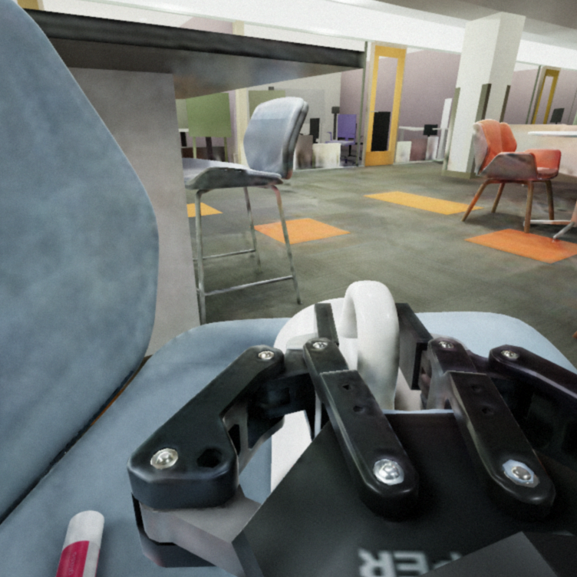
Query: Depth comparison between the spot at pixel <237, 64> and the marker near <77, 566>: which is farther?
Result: spot at pixel <237, 64>
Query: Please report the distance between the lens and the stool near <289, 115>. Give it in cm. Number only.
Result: 153
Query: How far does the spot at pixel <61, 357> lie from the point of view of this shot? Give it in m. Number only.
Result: 0.26
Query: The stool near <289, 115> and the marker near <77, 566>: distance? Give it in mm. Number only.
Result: 1608
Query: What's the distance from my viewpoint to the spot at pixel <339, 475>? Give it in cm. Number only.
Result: 8
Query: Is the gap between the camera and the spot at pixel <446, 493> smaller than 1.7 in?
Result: no
